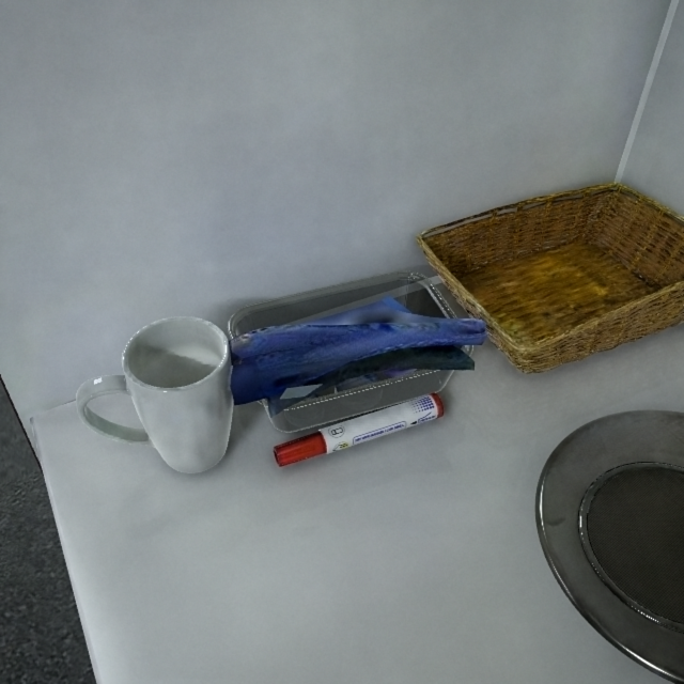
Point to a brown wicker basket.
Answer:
(586,305)

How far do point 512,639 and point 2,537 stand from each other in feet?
4.371

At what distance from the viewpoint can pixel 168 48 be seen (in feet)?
1.465

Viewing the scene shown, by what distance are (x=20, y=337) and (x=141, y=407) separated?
0.116m

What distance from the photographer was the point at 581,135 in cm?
66.5

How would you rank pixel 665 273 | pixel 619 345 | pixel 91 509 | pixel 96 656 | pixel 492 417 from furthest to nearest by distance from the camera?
pixel 665 273
pixel 619 345
pixel 492 417
pixel 91 509
pixel 96 656

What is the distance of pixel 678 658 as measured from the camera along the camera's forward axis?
444 millimetres

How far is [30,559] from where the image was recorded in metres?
1.468

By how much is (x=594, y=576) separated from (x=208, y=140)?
0.386 m

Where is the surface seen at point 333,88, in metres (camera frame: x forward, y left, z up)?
(0.517, 0.006, 0.178)

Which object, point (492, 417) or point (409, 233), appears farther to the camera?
point (409, 233)

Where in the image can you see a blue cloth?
(383, 321)

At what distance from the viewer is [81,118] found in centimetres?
44.9

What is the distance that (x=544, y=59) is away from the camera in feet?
1.928

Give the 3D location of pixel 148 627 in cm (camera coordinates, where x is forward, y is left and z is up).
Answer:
(45.6, 12.0, -17.6)

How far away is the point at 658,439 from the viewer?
56.4 cm

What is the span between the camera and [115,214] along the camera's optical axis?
0.501m

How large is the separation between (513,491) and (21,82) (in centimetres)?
41.3

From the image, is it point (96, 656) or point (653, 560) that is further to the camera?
point (653, 560)

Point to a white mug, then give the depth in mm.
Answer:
(199, 395), 469 mm
